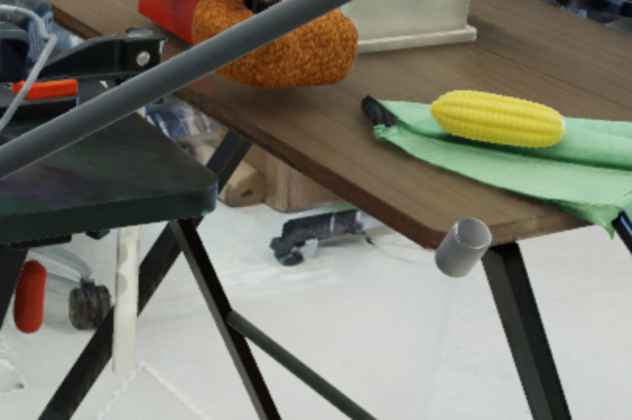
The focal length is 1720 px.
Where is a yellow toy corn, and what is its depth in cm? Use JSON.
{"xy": [550, 123], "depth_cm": 120.0}
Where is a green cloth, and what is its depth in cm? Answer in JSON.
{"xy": [586, 164], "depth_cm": 120.9}
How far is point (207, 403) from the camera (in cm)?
228.5
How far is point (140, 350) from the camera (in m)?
2.411
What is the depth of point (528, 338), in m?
1.173
